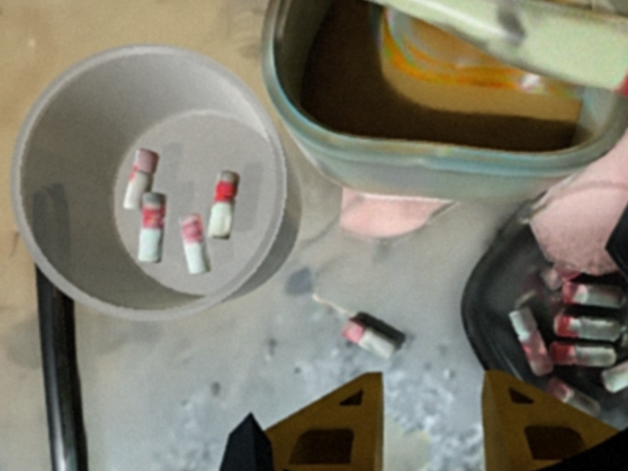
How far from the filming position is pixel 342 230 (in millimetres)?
193

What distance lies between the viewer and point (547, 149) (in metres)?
0.15

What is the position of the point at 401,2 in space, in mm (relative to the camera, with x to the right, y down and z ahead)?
(25, -64, 119)

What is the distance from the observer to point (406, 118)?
165mm

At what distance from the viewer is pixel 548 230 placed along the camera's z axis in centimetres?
15.3

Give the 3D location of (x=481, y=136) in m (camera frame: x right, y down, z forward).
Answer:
(0.065, -0.038, 0.159)

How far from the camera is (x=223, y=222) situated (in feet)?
0.63

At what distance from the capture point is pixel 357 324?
0.18 meters

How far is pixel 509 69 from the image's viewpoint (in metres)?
0.16

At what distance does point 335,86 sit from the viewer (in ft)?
0.57

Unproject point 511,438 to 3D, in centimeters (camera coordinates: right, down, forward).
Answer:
(3.7, 3.8, 7.5)

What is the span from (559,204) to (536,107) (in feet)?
0.13

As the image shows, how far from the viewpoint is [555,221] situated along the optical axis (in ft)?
0.51

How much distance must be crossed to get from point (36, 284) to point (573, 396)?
22.0 cm
